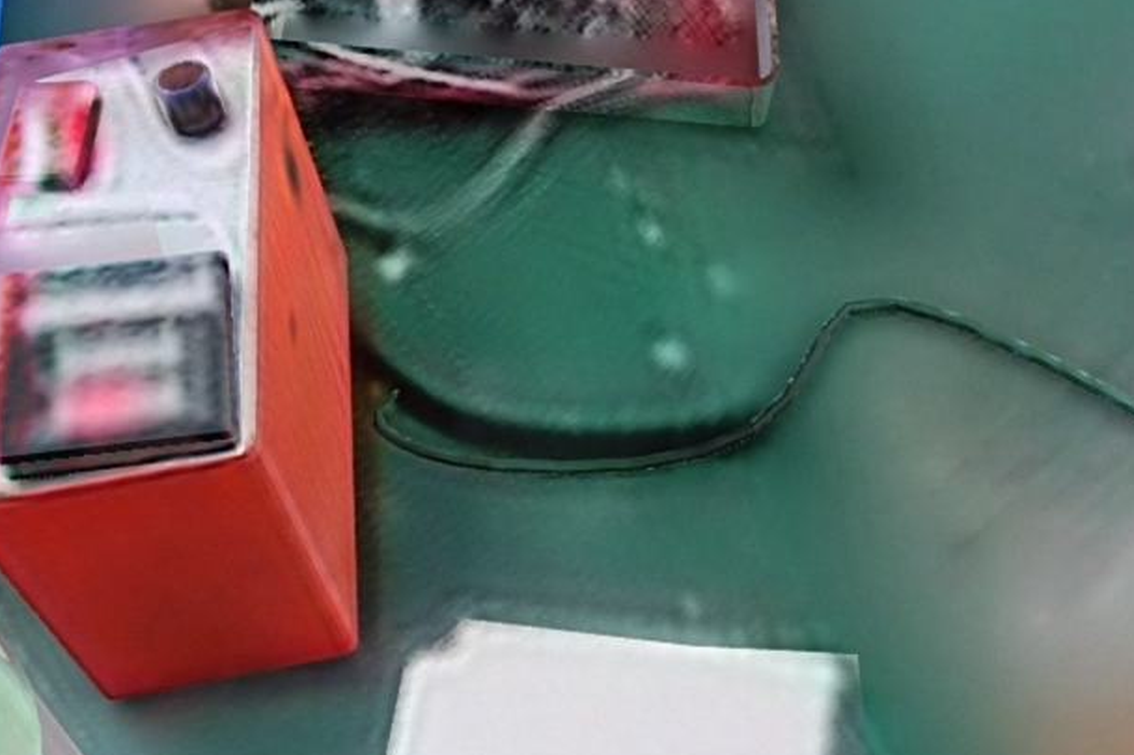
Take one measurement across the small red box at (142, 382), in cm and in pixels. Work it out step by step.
Actual size ≈ 17.3 cm
Opposite edges: (132, 26), (152, 693)
Apparent size = √((152 - 132)² + (693 - 26)²) = 667 px
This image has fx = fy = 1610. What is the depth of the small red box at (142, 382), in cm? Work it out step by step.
Distance = focal length × actual size / apparent size = 1610 × 17.3 / 667 = 41.8 cm
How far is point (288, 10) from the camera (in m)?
0.569
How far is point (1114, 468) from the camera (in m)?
0.457
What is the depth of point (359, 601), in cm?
44.2
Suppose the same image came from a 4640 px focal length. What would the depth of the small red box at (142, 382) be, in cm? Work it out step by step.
Distance = focal length × actual size / apparent size = 4640 × 17.3 / 667 = 120.3 cm
